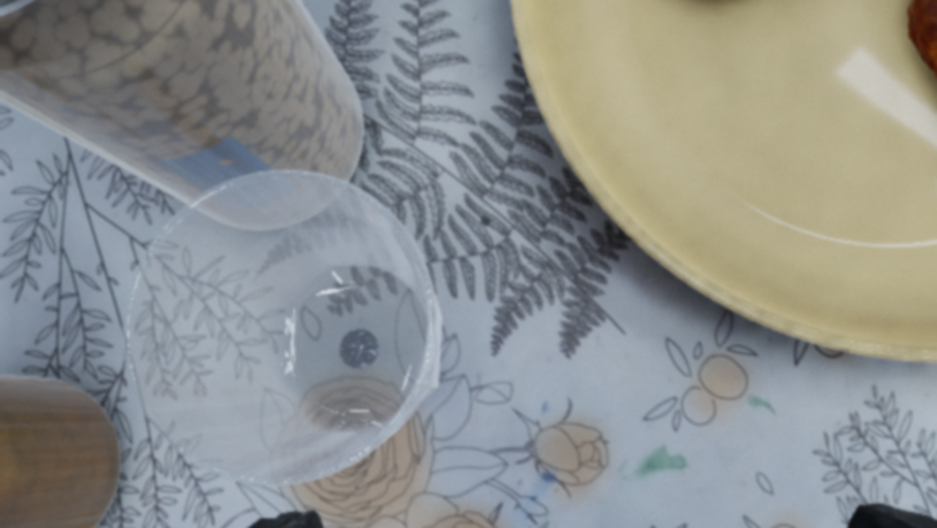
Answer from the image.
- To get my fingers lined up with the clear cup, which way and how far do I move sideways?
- left: 6.5 centimetres
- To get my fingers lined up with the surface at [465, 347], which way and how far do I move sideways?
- left: 2.1 centimetres
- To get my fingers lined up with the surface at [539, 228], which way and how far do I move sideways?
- left: 0.1 centimetres
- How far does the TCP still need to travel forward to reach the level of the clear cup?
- 10.6 centimetres
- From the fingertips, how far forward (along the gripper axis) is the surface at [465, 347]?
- 11.1 centimetres
